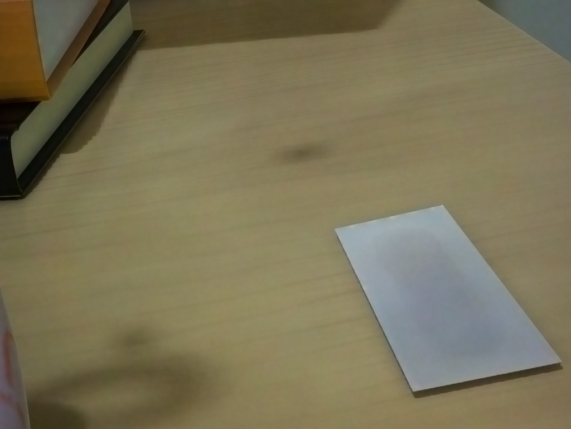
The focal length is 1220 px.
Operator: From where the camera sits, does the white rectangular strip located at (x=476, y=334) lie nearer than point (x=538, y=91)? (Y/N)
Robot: Y
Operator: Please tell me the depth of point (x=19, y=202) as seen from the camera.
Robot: ~420 mm
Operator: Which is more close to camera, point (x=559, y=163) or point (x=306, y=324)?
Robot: Point (x=306, y=324)
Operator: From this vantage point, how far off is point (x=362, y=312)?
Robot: ~325 mm
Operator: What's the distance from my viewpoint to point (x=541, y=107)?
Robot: ~455 mm
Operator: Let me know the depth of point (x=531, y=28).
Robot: ~1069 mm
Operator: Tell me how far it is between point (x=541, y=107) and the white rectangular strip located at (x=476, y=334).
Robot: ~173 mm
